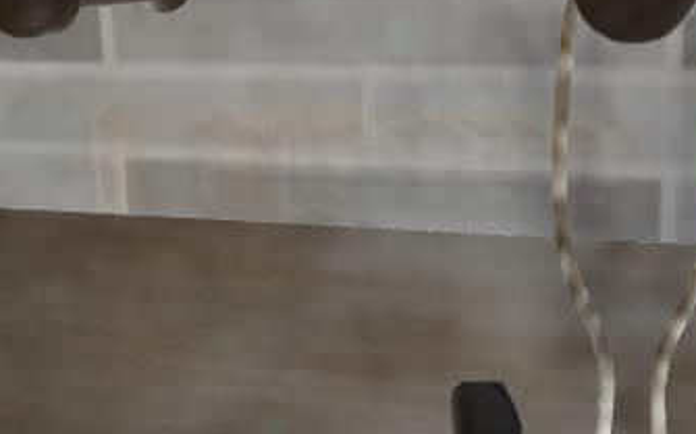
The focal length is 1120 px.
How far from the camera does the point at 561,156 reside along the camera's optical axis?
16.5cm

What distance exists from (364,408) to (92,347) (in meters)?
0.071

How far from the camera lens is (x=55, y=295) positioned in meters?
0.277

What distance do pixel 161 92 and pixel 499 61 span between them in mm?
70

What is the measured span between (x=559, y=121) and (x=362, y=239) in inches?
3.46

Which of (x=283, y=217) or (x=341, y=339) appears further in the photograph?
(x=341, y=339)

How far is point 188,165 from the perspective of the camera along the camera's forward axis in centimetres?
22.8

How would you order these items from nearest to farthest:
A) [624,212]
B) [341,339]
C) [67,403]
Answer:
1. [624,212]
2. [341,339]
3. [67,403]

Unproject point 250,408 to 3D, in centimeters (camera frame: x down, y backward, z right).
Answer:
(4.5, -26.5, -2.3)

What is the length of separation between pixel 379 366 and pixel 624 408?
0.054m

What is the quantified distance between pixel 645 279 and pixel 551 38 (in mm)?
58

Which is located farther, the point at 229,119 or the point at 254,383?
the point at 254,383

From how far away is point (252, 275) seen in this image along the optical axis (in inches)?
10.09

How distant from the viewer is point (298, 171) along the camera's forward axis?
0.219 m

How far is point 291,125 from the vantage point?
0.218 metres

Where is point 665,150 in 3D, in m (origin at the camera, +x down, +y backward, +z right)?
(-0.012, -0.194, 0.056)

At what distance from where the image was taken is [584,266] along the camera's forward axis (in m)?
0.228

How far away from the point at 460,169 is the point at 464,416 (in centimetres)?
6.8

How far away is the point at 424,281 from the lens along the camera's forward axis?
24.2 cm

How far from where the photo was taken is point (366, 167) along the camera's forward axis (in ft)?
0.703

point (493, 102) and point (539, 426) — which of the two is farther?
point (539, 426)

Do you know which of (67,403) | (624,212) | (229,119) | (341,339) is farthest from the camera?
(67,403)

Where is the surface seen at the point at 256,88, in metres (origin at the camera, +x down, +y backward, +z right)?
(-0.025, -0.218, -0.018)
